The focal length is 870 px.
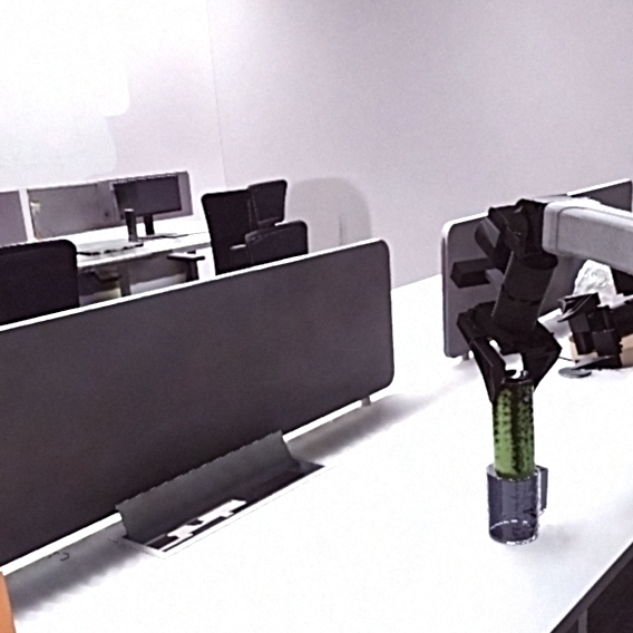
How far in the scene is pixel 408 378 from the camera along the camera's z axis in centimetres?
200.3

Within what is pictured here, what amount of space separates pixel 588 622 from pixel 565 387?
0.801 meters

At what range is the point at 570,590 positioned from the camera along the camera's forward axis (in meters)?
1.034

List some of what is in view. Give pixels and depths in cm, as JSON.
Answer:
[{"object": "green metal can", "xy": [507, 424], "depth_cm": 113.1}, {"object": "cable hatch lid", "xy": [198, 488], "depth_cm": 139.8}]

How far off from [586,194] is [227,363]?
150.4 centimetres

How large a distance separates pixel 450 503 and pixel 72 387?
1.934ft

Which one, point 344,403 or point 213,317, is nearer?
point 213,317

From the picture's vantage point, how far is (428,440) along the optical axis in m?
1.590

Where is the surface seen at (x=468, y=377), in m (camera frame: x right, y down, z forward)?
(0.350, 0.140, 1.972)

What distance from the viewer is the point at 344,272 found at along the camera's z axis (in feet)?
5.666

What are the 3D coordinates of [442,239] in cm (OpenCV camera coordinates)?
(28.8, -17.4, 198.4)

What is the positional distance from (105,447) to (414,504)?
1.570ft

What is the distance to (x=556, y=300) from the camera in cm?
249.0

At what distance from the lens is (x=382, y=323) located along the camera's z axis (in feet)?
6.042

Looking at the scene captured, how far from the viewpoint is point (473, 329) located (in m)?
1.131

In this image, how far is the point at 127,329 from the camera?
1.328 m

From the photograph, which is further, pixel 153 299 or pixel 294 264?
pixel 294 264

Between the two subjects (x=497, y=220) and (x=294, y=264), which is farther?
(x=294, y=264)
